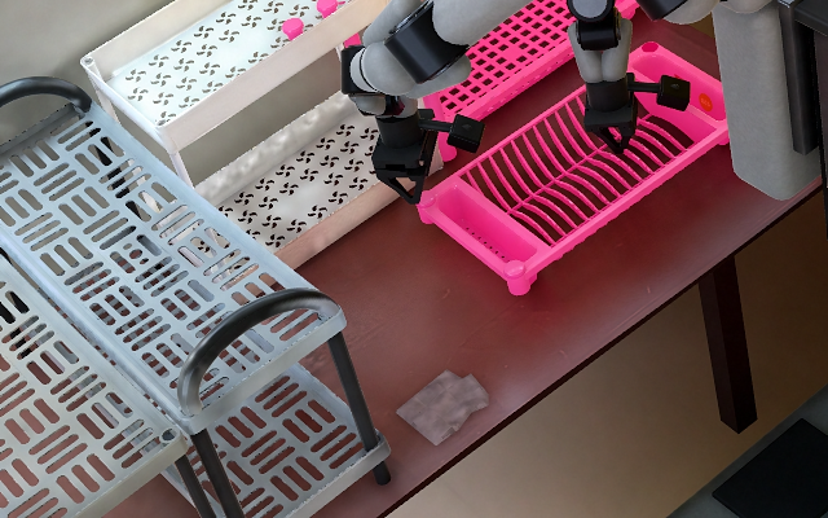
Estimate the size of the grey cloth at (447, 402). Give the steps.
Real size ≈ 10.3 cm
Opposite edges: (415, 429), (475, 380)
Size in pixels = √((475 - 415)² + (429 - 380)²) = 77 px
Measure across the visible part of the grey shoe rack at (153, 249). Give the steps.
Real size ≈ 67.4 cm
Opposite edges: (8, 83), (343, 490)
Size in pixels = √((343 - 8)² + (490 - 83)²) = 527 px
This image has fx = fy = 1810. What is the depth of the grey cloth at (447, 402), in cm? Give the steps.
Depth = focal length × real size / size in pixels = 1810 × 10.3 / 77 = 242.1 cm
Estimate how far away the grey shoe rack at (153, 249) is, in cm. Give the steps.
Depth = focal length × real size / size in pixels = 1810 × 67.4 / 527 = 231.5 cm
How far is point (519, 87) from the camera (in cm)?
261.5
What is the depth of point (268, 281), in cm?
249.5
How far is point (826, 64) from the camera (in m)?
1.937
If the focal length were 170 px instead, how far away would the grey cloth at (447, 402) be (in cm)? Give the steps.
Depth = focal length × real size / size in pixels = 170 × 10.3 / 77 = 22.7 cm
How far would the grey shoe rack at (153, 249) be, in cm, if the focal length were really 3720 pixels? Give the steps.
Depth = focal length × real size / size in pixels = 3720 × 67.4 / 527 = 475.8 cm
